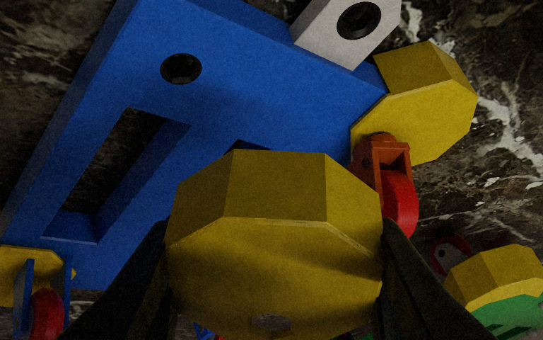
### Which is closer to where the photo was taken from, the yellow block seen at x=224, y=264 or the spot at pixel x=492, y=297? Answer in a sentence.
Of the yellow block seen at x=224, y=264 and the spot at pixel x=492, y=297, the lower depth value goes to the yellow block seen at x=224, y=264.

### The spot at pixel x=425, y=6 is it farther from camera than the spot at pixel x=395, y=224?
yes

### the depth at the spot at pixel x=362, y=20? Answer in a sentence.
The z-distance from the camera to the spot at pixel x=362, y=20 is 17.4 cm.

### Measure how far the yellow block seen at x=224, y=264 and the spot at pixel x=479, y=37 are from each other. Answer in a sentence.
Taking depth into account, the yellow block seen at x=224, y=264 and the spot at pixel x=479, y=37 are 15.2 cm apart.

